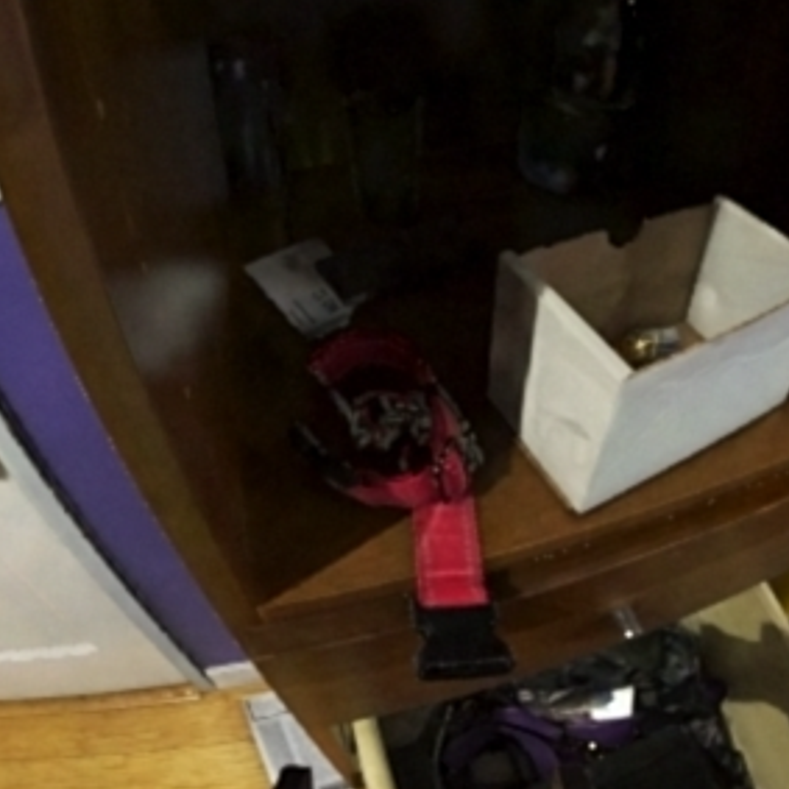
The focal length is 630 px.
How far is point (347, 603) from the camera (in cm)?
23.9
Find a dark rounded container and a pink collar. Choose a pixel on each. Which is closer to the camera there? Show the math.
Dark rounded container: at (556, 157), depth ~ 45.0 cm
Pink collar: at (461, 595), depth ~ 22.3 cm
Depths: 22.3 < 45.0
Answer: pink collar
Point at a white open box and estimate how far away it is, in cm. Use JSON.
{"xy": [715, 296], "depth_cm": 32.2}
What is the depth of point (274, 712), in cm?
112.9
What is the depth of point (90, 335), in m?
0.126
